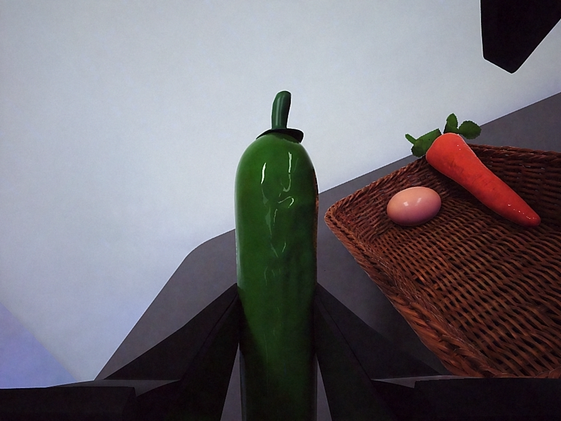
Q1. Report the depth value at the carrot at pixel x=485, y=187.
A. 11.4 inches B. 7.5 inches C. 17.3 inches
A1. A. 11.4 inches

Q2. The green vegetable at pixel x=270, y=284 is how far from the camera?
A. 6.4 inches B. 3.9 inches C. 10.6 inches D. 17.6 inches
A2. B. 3.9 inches

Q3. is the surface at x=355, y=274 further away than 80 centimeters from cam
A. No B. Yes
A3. A. No

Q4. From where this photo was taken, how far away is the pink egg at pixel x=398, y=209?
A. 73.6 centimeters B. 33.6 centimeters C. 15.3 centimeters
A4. B. 33.6 centimeters

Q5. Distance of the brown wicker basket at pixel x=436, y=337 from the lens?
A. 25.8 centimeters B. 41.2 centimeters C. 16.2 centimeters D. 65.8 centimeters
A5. C. 16.2 centimeters

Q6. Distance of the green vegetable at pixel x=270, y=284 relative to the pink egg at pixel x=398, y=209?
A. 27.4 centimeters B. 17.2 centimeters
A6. A. 27.4 centimeters

